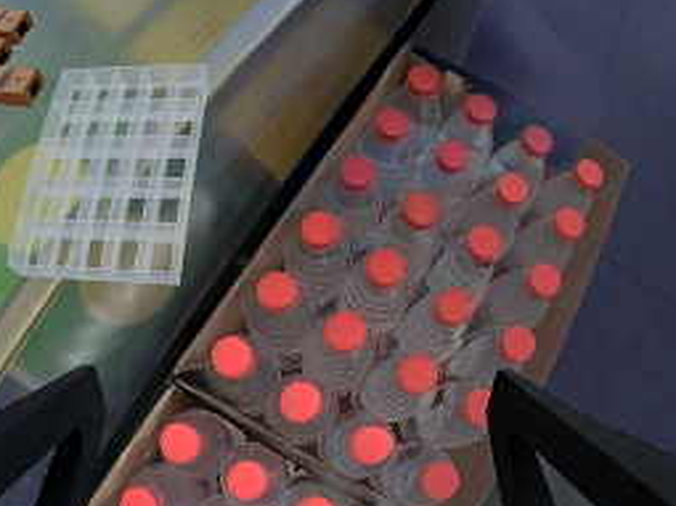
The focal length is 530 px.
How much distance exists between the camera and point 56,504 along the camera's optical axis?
3.44 inches

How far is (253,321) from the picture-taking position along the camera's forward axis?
1.504ft

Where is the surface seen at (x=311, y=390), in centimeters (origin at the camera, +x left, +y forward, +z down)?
(2.0, 39.1, 10.4)

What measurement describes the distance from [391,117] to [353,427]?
281mm

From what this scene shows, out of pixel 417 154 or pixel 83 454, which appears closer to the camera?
pixel 83 454

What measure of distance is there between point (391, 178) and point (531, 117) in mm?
162

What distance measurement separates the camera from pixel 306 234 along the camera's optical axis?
1.439ft

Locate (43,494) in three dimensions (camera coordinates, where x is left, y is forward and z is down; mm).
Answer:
(59, 88, 49)

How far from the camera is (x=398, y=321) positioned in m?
0.50

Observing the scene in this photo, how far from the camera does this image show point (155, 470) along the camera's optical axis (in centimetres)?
41.9

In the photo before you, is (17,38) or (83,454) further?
(17,38)

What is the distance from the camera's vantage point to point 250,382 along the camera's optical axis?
0.42m

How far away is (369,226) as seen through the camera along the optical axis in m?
0.52

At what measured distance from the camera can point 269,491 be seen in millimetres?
400

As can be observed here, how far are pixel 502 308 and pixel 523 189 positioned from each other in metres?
0.11

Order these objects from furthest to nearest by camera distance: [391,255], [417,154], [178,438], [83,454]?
[417,154], [391,255], [178,438], [83,454]

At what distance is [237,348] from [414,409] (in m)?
0.16

